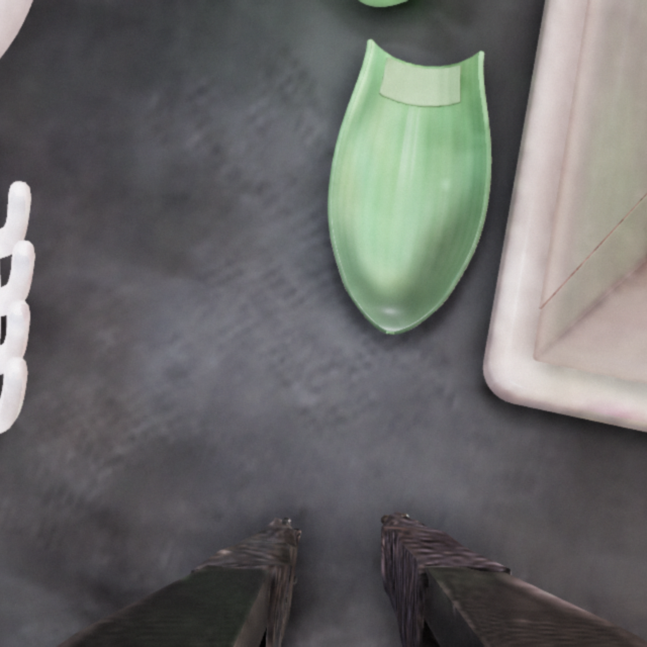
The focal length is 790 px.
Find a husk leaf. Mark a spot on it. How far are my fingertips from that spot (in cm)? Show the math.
Where the fingertips would meet: pixel (339, 530), depth ≈ 15.0 cm
Husk leaf: pixel (395, 238), depth ≈ 17.1 cm
Ahead = object depth - fingertip depth = 17.1 - 15.0 = 2.1 cm
Right of the fingertips ≈ 1.3 cm
Down from the fingertips ≈ -5.8 cm
Total distance = √(ahead² + right² + down²) = √(2.1² + 1.3² + (-5.8)²) = 6.3 cm
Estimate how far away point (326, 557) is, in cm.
15.7
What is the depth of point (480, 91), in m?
0.170
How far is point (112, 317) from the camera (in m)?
0.171
